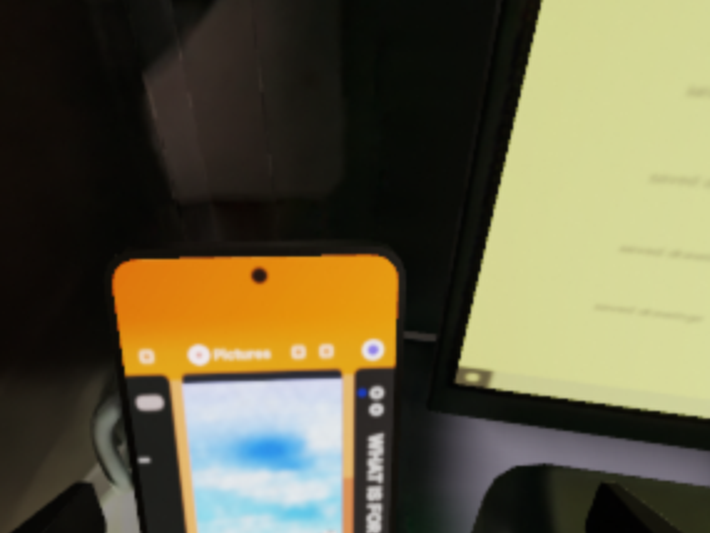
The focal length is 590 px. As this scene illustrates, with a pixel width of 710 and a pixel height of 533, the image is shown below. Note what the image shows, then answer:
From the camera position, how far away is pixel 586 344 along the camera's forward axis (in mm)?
186

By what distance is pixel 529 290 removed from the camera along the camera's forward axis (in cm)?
17.7

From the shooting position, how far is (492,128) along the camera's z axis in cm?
15.0

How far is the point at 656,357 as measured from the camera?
0.185m

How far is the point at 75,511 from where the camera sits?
100 mm

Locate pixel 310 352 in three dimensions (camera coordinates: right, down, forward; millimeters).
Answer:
(-13, 26, 163)

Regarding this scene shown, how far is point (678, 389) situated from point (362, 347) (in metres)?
0.108

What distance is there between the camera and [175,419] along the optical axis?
162mm

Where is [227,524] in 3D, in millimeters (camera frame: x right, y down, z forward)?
(-40, 81, 171)

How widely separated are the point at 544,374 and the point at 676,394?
4.3 cm

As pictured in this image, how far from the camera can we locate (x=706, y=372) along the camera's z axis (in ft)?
0.609

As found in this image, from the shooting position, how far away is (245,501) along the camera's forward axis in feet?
0.559

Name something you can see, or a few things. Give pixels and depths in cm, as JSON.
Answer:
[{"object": "phone", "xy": [225, 484], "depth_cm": 16.8}]
